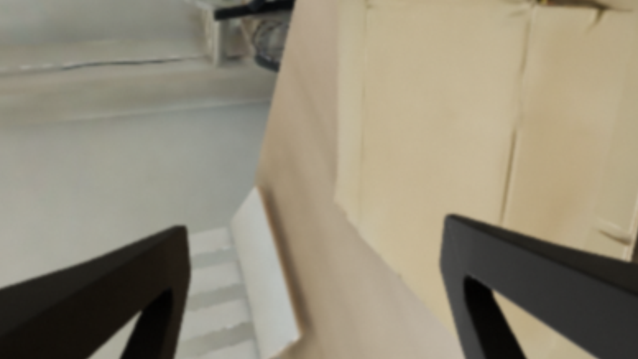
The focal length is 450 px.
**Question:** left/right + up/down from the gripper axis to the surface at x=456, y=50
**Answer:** 0.079 m right / 0.021 m up

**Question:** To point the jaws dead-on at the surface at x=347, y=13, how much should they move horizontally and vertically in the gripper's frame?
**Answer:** 0.034 m right / 0.029 m up

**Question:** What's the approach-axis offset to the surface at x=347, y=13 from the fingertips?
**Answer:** approx. 0.266 m

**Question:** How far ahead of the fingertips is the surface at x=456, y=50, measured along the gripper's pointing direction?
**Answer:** approx. 0.147 m

